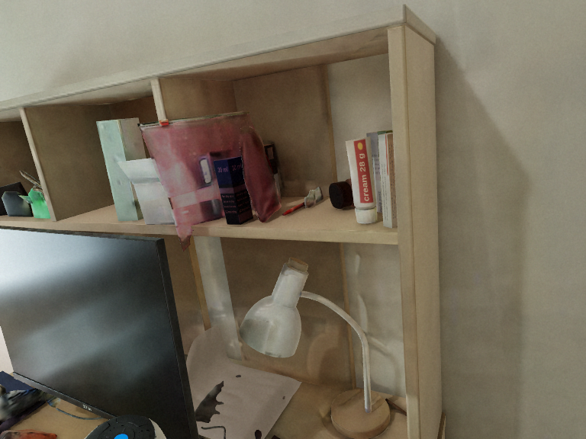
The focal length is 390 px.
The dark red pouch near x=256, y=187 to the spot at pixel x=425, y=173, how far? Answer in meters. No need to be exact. 0.27m
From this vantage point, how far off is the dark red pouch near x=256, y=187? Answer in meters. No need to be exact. 0.64m
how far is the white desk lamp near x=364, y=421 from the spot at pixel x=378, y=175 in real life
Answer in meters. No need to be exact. 0.52m
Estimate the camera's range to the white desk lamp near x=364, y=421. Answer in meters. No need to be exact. 0.79m
